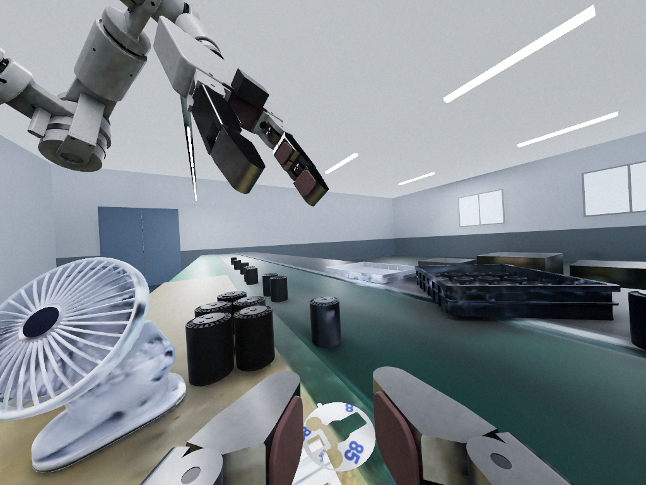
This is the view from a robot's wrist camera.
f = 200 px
<question>The black cylinder located at (x=282, y=286) or the white desk fan located at (x=110, y=341), farther from camera?</question>
<answer>the black cylinder</answer>
<question>How far off is the black crate located at (x=597, y=304) from whoever took this picture, in m? Round it.</question>
<answer>approx. 0.40 m</answer>
<question>Tell me how far into the scene the point at (x=31, y=470) sits, measured from the camera. Give it in m. Round it.</question>
<answer>approx. 0.18 m</answer>
<question>I'd like the distance from the camera to the white tray located at (x=385, y=269). Give it in m. Round it.</question>
<answer>approx. 1.15 m</answer>
<question>Estimate, in the real 3D scene, the distance from the point at (x=440, y=319) to the black cylinder located at (x=282, y=286). Give it in m. Round it.</question>
<answer>approx. 0.48 m</answer>
